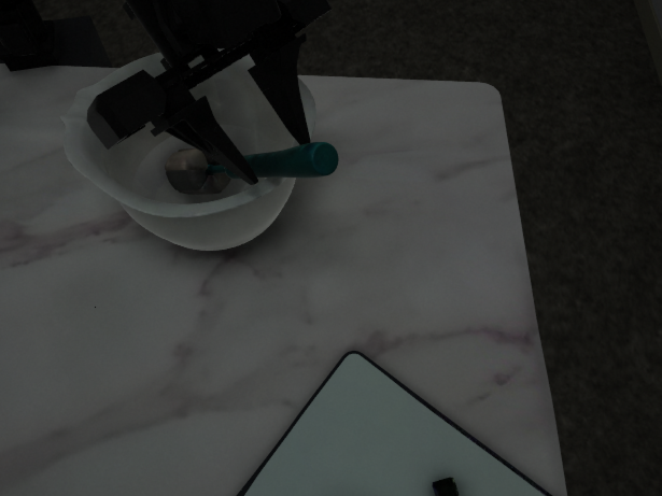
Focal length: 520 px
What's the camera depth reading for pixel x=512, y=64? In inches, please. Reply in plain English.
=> 70.8 inches.
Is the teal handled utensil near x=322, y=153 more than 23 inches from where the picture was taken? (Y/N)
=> N.
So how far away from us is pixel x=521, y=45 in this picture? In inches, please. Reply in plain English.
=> About 72.9 inches from the camera.
